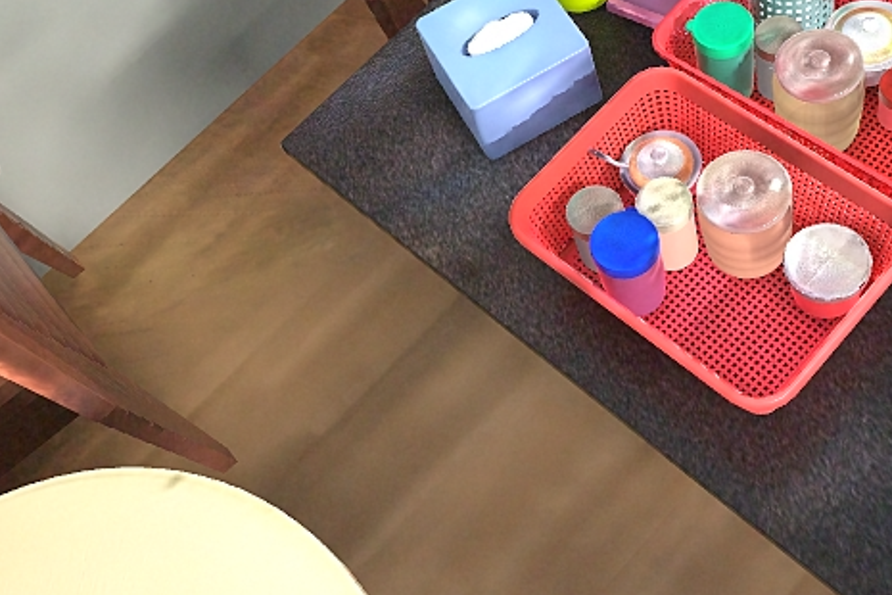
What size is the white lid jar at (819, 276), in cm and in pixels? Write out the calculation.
Physical size ≈ 8.1 cm
Endpoints: (803, 309), (845, 226)
Size in pixels = √((845 - 803)² + (309 - 226)²) = 93 px
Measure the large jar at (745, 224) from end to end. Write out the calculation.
Physical size ≈ 11.7 cm
Endpoints: (745, 150), (745, 277)
Size in pixels = 277 - 150 = 127 px
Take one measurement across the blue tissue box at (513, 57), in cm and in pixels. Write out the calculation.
Physical size ≈ 15.1 cm
Endpoints: (447, 95), (574, 23)
Size in pixels = √((574 - 447)² + (95 - 23)²) = 146 px
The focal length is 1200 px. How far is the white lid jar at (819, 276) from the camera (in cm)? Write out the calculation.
Distance = focal length · physical size / size in pixels = 1200 · 8.1 / 93 = 104.5 cm
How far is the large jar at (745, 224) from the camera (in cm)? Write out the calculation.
Distance = focal length · physical size / size in pixels = 1200 · 11.7 / 127 = 110.6 cm
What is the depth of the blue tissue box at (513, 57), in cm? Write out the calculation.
Distance = focal length · physical size / size in pixels = 1200 · 15.1 / 146 = 124.1 cm
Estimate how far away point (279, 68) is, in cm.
226.3
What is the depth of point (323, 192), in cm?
210.8
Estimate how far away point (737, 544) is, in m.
1.692
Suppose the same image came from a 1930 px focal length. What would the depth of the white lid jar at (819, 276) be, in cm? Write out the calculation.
Distance = focal length · physical size / size in pixels = 1930 · 8.1 / 93 = 168.1 cm
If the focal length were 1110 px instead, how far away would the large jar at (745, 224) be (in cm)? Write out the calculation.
Distance = focal length · physical size / size in pixels = 1110 · 11.7 / 127 = 102.3 cm
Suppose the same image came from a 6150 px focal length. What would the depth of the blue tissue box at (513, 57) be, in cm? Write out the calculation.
Distance = focal length · physical size / size in pixels = 6150 · 15.1 / 146 = 636.1 cm
